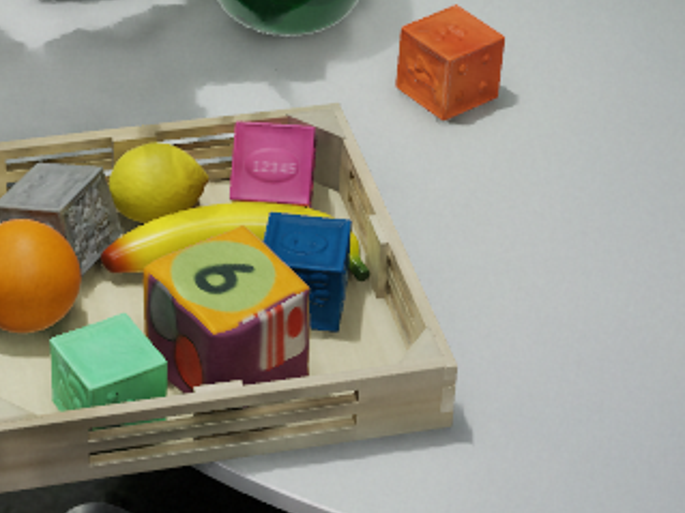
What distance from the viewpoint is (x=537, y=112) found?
1996 millimetres

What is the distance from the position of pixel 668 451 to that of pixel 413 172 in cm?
31.5

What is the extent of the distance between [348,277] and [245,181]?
9.5 cm

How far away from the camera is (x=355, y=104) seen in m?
1.993

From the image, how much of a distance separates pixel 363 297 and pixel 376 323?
27 millimetres

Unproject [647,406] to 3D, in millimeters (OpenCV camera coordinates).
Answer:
(193, 95, 1756)

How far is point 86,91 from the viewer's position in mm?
1990

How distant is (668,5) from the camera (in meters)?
2.112

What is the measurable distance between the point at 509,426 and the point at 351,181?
229 mm

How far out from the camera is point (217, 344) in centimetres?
167.1

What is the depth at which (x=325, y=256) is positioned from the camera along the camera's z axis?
1770 millimetres

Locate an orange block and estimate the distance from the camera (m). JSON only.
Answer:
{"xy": [428, 69], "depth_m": 1.972}

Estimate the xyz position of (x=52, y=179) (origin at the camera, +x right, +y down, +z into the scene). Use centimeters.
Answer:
(-19.3, -5.1, 181.3)

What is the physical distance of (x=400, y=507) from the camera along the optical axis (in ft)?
5.493

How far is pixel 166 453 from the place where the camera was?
5.516ft
